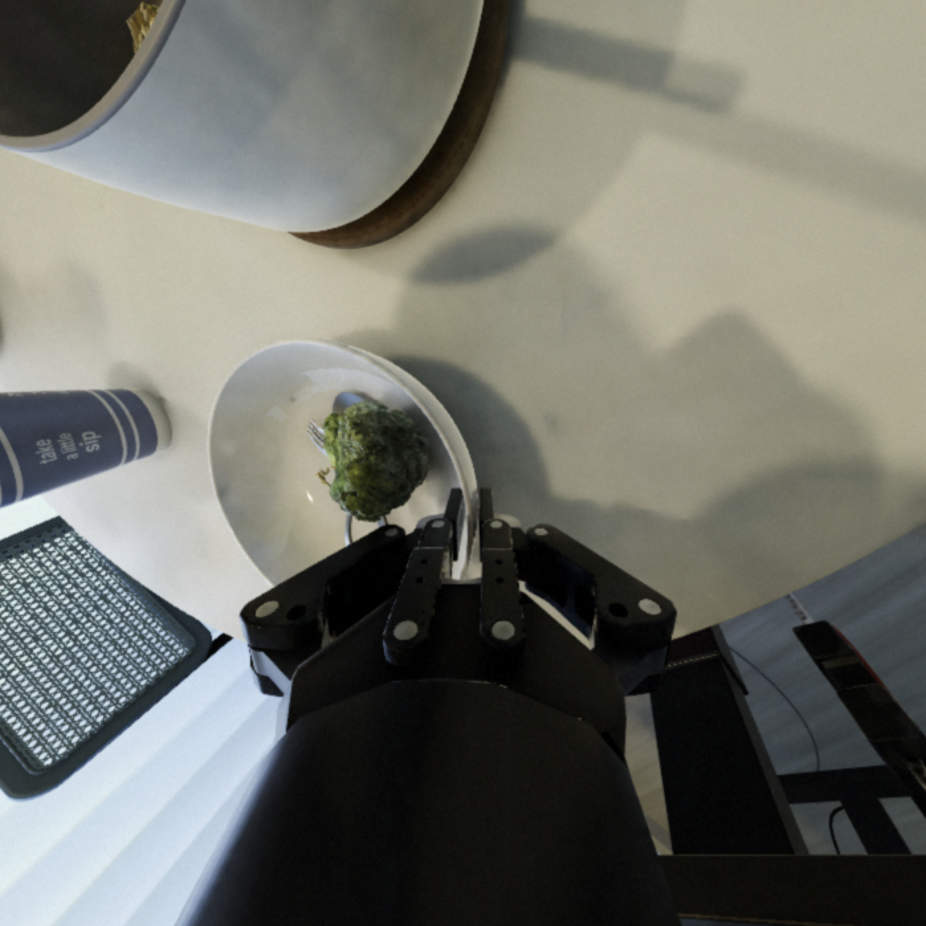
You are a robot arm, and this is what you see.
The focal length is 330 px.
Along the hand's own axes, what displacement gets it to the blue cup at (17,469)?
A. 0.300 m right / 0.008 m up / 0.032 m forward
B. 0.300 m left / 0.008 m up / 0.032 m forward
B
